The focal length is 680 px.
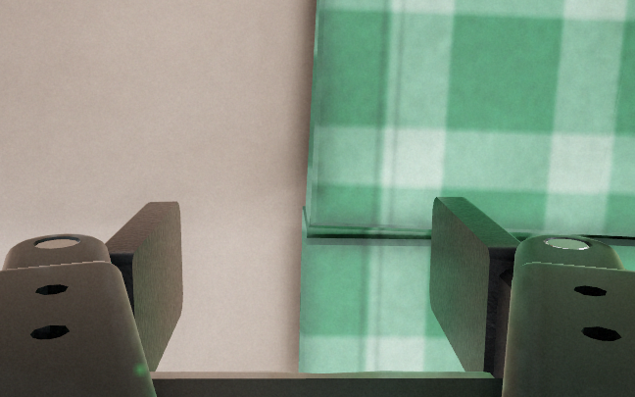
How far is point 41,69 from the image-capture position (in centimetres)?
16.1

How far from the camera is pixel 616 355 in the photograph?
0.04 meters

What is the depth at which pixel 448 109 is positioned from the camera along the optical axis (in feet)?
0.52

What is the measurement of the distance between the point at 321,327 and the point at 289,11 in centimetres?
7.7

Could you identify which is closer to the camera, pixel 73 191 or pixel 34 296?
pixel 34 296

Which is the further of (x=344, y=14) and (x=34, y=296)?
(x=344, y=14)

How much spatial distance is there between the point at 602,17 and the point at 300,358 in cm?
10.7

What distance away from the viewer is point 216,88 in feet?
0.54

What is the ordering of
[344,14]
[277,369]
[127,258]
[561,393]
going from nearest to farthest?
[561,393] < [127,258] < [344,14] < [277,369]

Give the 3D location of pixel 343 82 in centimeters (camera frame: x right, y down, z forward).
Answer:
(0.6, -2.7, 15.5)

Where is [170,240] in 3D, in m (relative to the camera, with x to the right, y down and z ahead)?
(-0.025, 0.007, 0.117)

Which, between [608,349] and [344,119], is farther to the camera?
[344,119]

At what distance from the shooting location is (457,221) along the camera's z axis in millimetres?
108

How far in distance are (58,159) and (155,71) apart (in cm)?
3.3

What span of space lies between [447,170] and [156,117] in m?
0.07

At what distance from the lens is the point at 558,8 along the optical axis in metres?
0.15

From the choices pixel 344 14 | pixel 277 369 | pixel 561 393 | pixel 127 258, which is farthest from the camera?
pixel 277 369

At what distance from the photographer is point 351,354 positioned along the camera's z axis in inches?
6.55

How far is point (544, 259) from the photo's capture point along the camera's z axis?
7.7 cm

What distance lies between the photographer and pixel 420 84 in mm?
156

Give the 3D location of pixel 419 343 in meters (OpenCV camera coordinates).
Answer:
(0.025, 0.035, 0.167)

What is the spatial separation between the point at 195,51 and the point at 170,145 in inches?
0.93

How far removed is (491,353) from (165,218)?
5.5 cm
